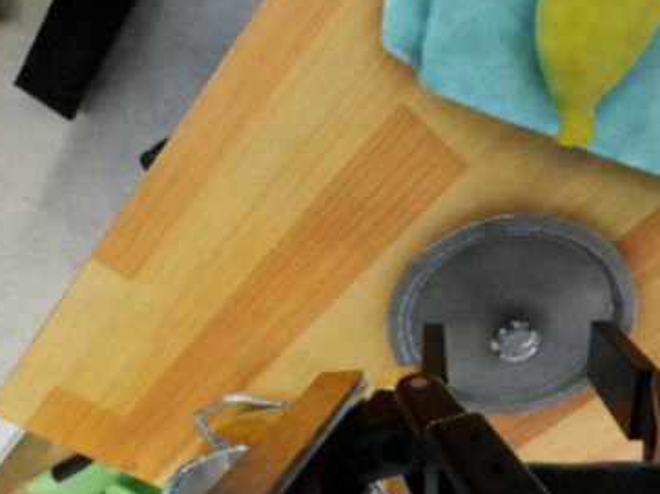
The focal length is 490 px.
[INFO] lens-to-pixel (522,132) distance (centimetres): 15.0
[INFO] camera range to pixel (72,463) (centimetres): 38.5
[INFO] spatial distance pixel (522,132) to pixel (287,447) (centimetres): 11.7
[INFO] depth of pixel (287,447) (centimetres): 9.2
